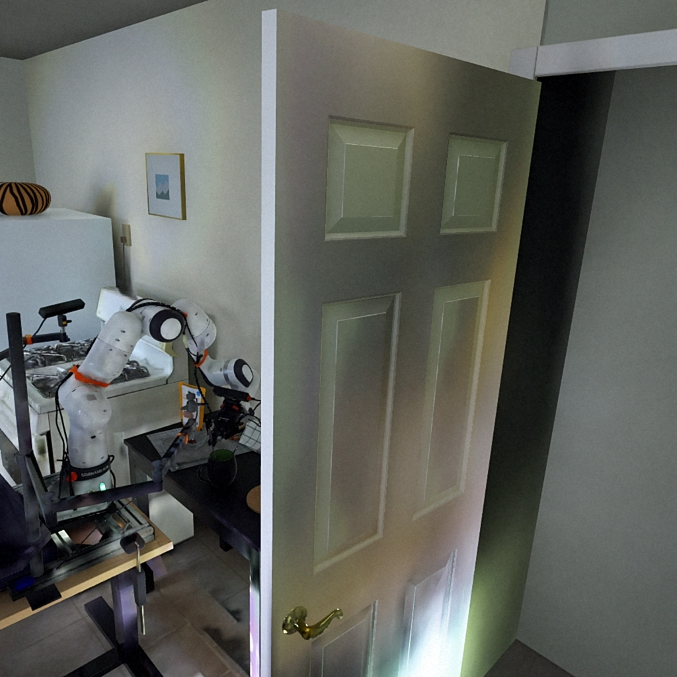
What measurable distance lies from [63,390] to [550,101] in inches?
62.85

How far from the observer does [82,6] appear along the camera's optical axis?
2302 mm

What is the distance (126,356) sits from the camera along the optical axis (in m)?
1.655

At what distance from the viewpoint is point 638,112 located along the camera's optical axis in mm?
1620

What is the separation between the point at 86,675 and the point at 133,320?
1.270 metres

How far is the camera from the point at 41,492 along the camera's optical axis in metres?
1.195

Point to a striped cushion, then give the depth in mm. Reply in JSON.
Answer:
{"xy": [40, 196], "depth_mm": 2801}

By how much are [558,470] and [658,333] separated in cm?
61.8

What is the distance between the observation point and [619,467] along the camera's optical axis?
1.843m

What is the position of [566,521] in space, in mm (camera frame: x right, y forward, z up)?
(844, 2013, -675)

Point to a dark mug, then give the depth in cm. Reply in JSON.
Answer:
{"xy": [225, 474], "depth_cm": 188.5}

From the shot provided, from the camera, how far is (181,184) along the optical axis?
2476 millimetres

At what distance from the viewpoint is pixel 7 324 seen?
1253 mm

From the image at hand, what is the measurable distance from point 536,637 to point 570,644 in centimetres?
14.2

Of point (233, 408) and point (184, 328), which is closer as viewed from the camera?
point (184, 328)

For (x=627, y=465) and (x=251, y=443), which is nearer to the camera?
(x=627, y=465)

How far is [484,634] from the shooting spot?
198.6 cm

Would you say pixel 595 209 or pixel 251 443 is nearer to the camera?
pixel 595 209

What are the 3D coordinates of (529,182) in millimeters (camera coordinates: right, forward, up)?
(497, 1422, 406)
